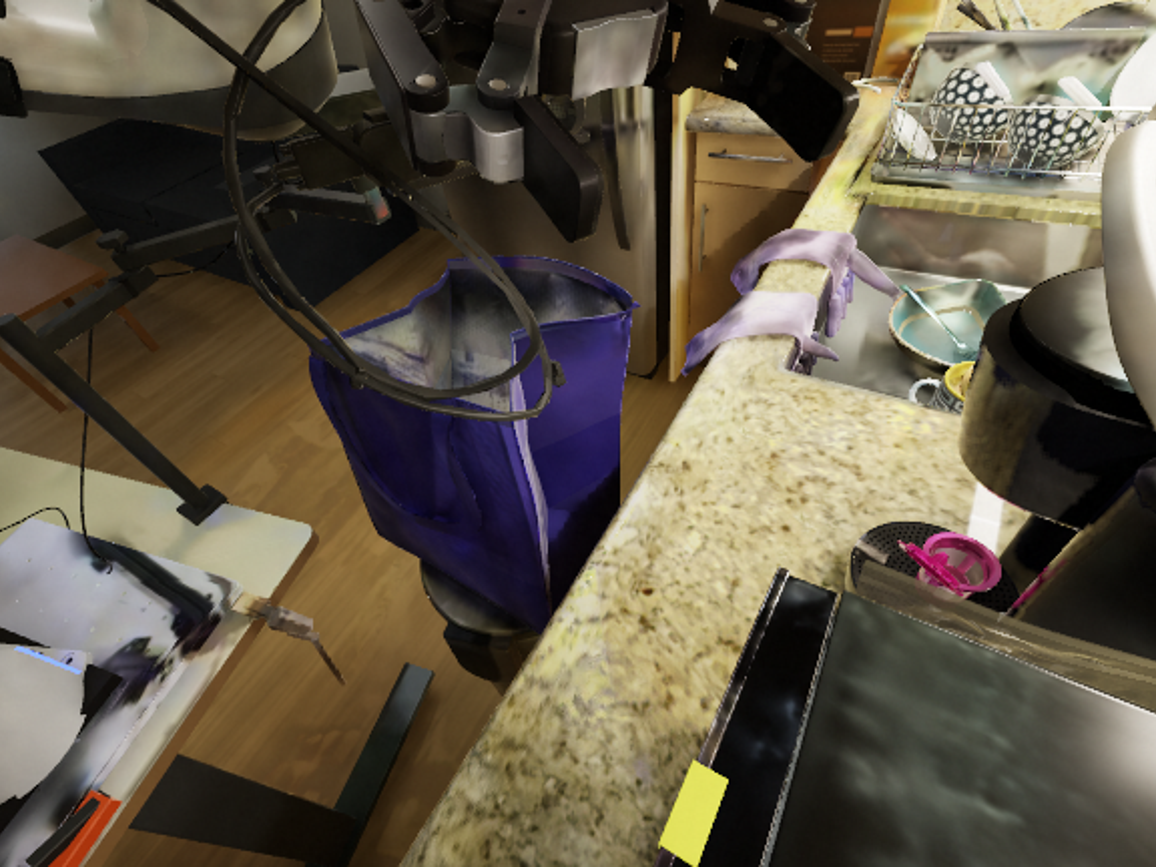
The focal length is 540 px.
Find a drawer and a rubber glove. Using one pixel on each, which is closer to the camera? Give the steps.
Drawer: at (731, 167), depth ~ 139.3 cm
Rubber glove: at (829, 247), depth ~ 85.2 cm
Compare the depths: 85.2 < 139.3
Closer to the camera: rubber glove
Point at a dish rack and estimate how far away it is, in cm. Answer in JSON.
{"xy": [1048, 183], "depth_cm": 89.0}
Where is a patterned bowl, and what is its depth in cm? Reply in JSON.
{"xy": [1034, 135], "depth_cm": 83.2}
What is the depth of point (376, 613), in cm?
151.5
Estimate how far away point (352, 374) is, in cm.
21.2
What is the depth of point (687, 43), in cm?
18.4
